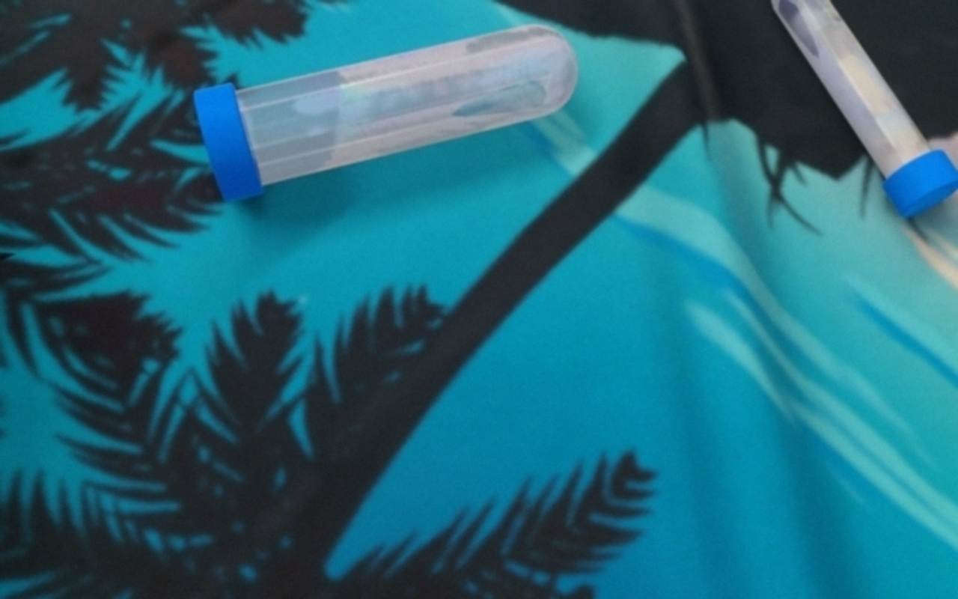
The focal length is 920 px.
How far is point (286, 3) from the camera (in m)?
0.306
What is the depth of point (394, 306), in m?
0.273
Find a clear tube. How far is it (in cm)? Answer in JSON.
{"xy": [830, 53], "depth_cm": 29.0}
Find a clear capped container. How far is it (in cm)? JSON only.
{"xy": [320, 105], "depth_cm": 26.1}
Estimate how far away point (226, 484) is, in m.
0.255
